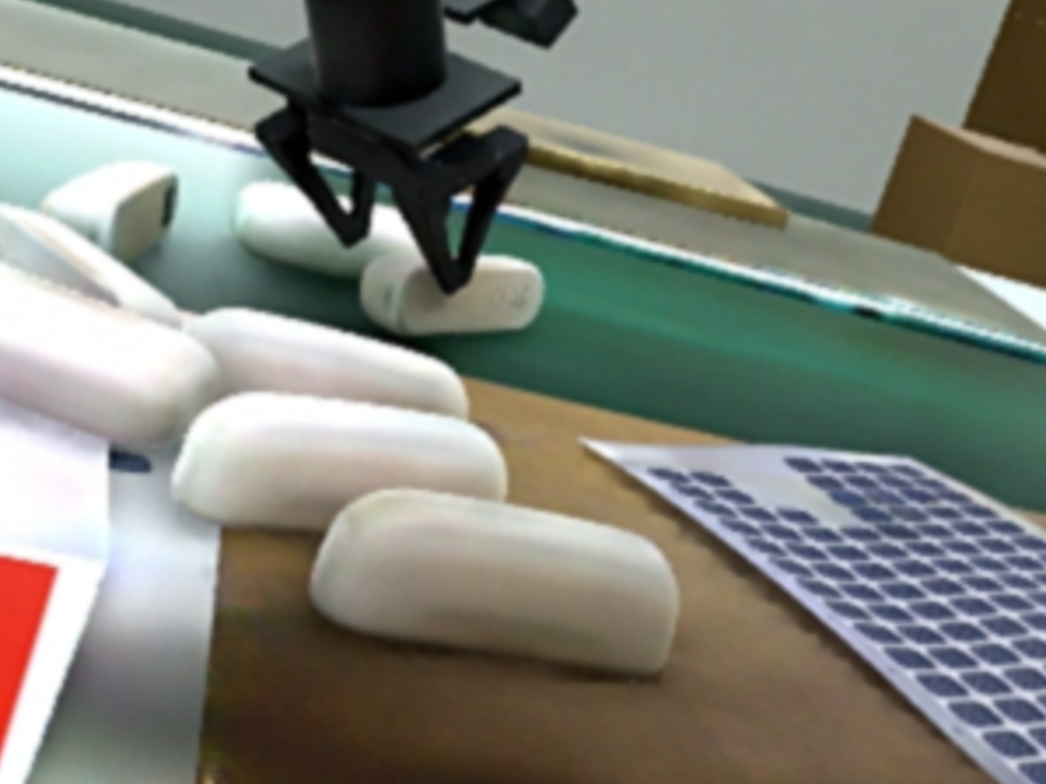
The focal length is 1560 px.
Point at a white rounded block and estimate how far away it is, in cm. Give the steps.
Position in the image: (96, 341)
Opposite edges: (31, 412), (76, 292)
Apparent span = √((76 - 31)² + (412 - 292)²) = 128 px
Real span ≈ 4.3 cm
Distance from the camera = focal length · real span / apparent span = 1560 · 4.3 / 128 = 52.4 cm
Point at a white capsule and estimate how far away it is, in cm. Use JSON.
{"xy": [425, 302], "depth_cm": 71.6}
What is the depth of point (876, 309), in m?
1.099
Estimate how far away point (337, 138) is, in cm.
66.3
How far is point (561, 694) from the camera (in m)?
0.438
